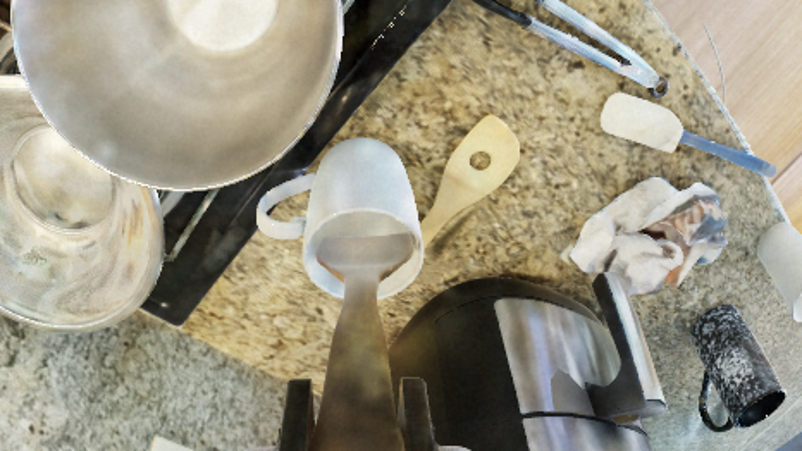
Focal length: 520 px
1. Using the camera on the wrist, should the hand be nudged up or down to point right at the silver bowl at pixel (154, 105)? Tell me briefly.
In the picture, up.
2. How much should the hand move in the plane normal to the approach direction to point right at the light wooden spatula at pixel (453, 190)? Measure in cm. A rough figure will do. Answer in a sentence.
The gripper should go 9 centimeters right and 5 centimeters down.
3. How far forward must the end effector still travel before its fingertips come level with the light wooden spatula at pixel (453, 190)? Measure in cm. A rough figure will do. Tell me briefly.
34 centimeters along the approach axis.
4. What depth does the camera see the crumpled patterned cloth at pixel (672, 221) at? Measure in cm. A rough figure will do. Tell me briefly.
Depth: 46 centimeters.
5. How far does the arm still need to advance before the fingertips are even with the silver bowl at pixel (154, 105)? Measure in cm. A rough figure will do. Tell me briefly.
Approx. 24 centimeters.
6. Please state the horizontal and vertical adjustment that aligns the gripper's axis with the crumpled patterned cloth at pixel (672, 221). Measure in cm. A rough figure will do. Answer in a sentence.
You'd move 32 centimeters right and 7 centimeters down.
